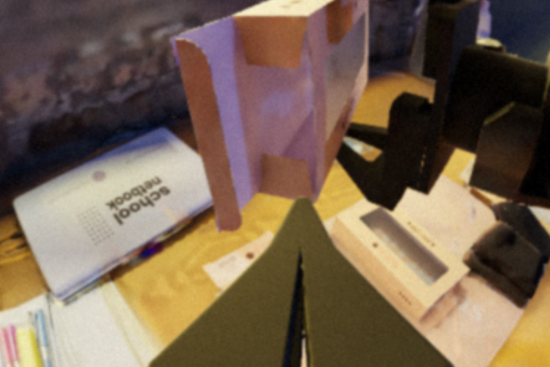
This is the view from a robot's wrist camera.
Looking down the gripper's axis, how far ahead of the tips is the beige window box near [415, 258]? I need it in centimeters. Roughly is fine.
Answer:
Something like 19 centimeters.
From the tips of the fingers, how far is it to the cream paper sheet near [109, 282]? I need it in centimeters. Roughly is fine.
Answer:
It measures 38 centimeters.
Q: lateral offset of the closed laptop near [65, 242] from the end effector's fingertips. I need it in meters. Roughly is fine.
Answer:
My estimate is 0.31 meters to the left.
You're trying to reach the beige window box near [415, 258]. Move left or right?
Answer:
I'd say right.
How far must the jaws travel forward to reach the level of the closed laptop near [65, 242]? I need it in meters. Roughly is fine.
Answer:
Something like 0.16 meters.
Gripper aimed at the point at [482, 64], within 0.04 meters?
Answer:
No.
